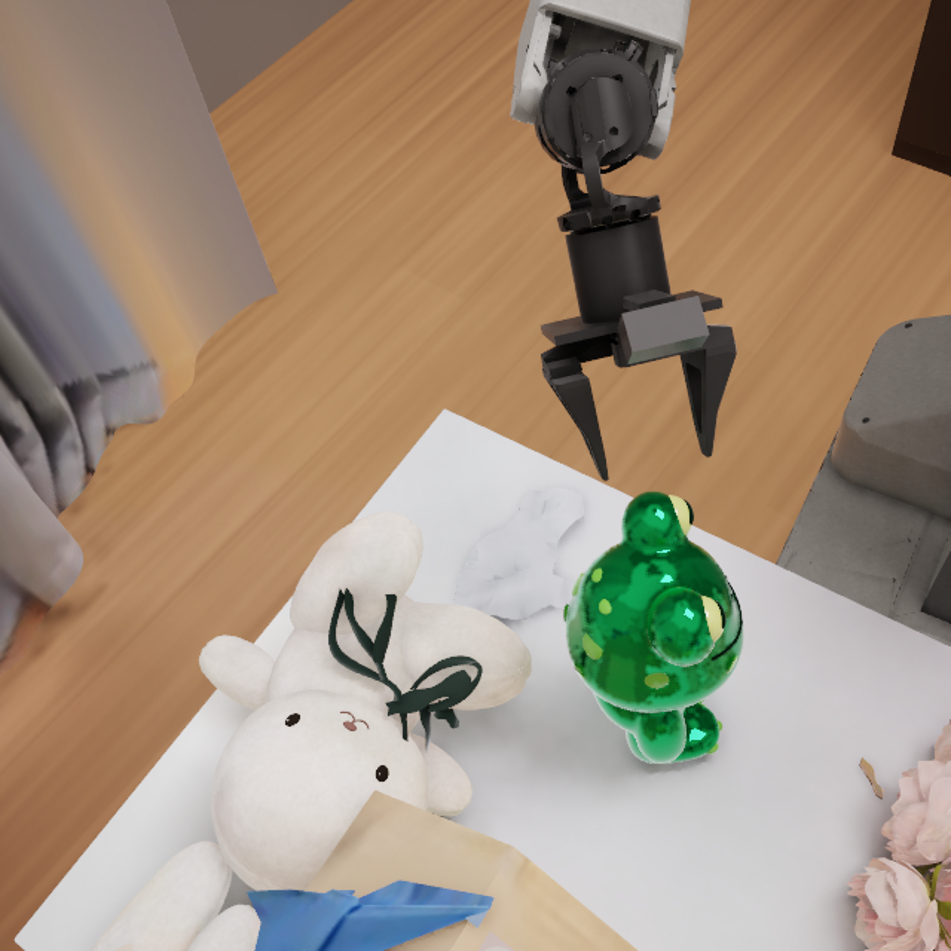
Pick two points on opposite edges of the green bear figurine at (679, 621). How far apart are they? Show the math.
Actual size ~ 11.6 cm
Endpoints: (578, 673), (735, 593)
Size in the image = sqrt((735 - 578)**2 + (673 - 593)**2) = 176 px
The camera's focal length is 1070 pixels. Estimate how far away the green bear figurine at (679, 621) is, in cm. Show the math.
Depth = focal length * actual size / size in the image = 1070 * 11.6 / 176 = 70.5 cm
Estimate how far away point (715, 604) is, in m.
0.638
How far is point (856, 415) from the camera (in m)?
1.423
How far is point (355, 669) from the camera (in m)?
0.795
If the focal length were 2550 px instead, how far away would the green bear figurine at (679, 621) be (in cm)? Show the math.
Depth = focal length * actual size / size in the image = 2550 * 11.6 / 176 = 168.1 cm
